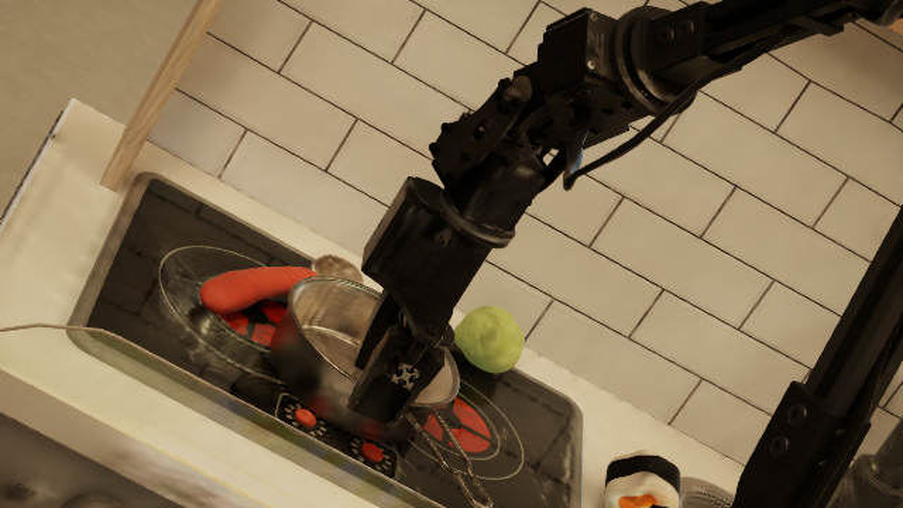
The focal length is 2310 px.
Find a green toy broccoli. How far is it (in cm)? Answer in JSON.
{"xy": [504, 340], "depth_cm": 125.3}
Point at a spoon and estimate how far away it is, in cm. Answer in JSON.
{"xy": [216, 298], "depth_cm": 115.3}
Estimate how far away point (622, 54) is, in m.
0.979
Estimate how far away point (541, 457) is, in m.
1.220
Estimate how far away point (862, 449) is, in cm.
134.2
